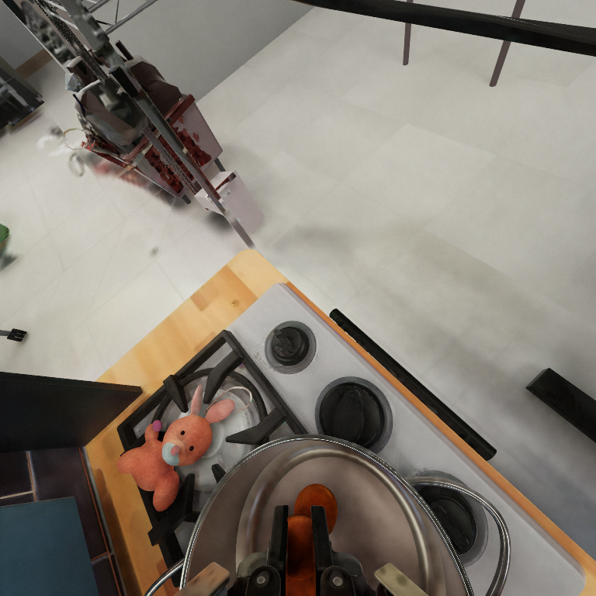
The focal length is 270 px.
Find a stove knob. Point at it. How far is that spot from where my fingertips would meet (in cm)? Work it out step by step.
Where the fingertips would meet: pixel (300, 521), depth ≈ 13.9 cm
Stove knob: pixel (293, 344), depth ≈ 23.3 cm
Forward = object depth − fingertip depth = 23.3 − 13.9 = 9.4 cm
Right of the fingertips ≈ -0.5 cm
Down from the fingertips ≈ -7.6 cm
Total distance = √(forward² + right² + down²) = √(9.4² + (-0.5)² + (-7.6)²) = 12.1 cm
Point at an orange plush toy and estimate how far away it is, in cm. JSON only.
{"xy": [141, 462], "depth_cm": 20.3}
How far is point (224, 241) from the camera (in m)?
1.15
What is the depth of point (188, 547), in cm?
13.4
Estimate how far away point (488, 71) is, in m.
1.14
